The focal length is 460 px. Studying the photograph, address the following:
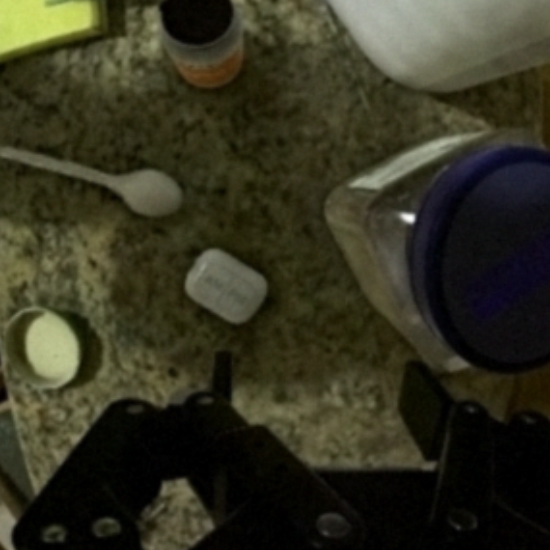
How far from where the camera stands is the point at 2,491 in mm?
794

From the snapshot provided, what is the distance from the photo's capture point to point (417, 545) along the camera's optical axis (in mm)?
70

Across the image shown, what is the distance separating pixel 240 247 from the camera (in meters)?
0.362

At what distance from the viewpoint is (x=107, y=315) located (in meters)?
0.365

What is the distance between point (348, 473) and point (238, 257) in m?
0.280

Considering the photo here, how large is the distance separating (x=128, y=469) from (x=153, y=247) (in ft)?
0.869

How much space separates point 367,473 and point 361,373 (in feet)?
1.005

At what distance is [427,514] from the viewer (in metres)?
0.079

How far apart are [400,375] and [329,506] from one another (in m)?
0.342

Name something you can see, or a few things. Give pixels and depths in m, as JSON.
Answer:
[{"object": "yellow sponge", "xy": [33, 29], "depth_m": 0.294}, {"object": "wooden chair", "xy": [12, 477], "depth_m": 0.750}, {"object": "white spoon", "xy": [136, 193], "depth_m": 0.334}]

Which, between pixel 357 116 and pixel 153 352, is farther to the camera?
pixel 153 352

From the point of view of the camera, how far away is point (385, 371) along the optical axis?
1.288 ft

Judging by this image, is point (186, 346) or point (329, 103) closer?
point (329, 103)

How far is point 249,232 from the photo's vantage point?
0.360 meters

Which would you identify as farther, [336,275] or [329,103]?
[336,275]

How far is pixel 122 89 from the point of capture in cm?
32.9

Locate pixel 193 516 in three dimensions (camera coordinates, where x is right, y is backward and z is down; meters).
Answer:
(-0.082, -0.413, 0.244)

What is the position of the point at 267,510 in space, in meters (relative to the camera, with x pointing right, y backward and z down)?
(-0.001, -0.076, 0.043)
